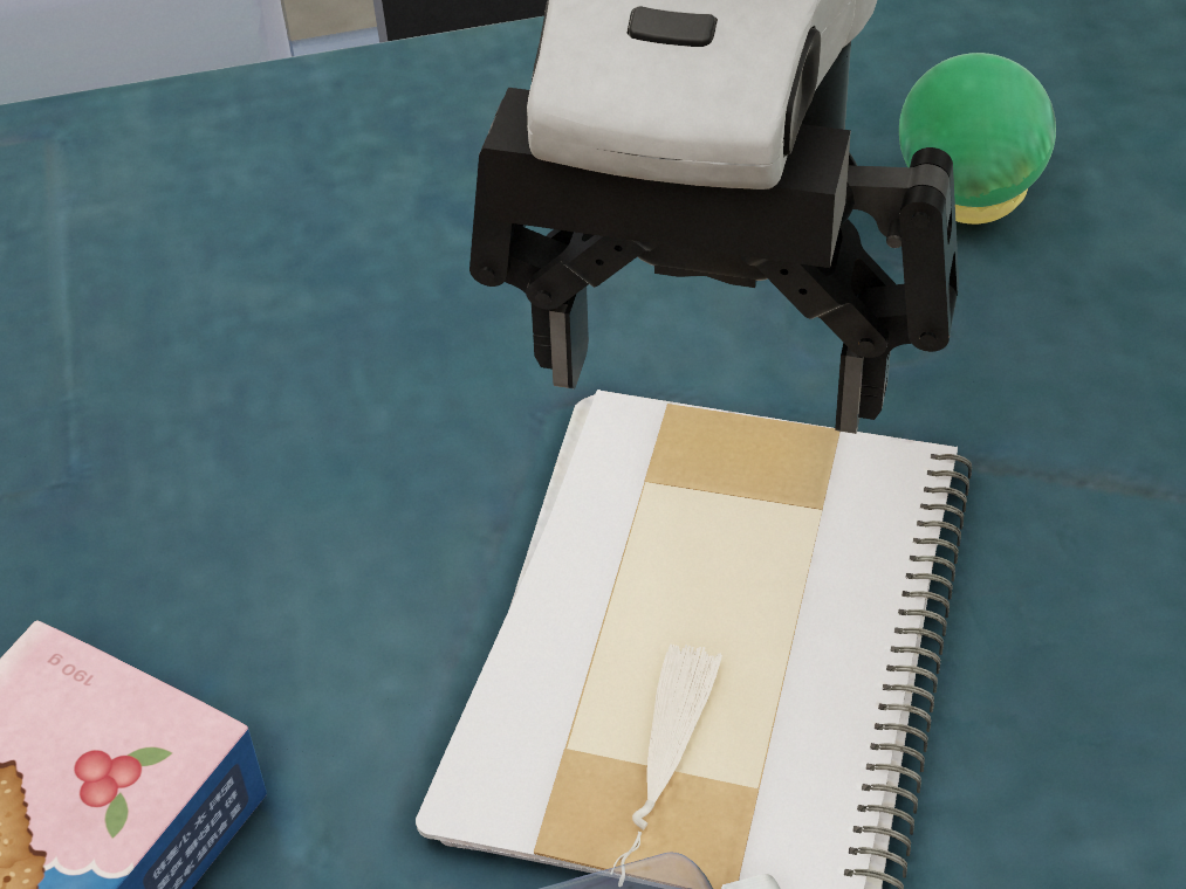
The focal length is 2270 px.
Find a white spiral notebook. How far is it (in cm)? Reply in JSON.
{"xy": [895, 512], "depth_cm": 86.0}
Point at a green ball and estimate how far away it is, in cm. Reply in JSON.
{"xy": [989, 91], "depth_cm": 92.5}
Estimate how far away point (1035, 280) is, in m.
0.952
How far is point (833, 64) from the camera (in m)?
0.610
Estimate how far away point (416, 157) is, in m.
1.047
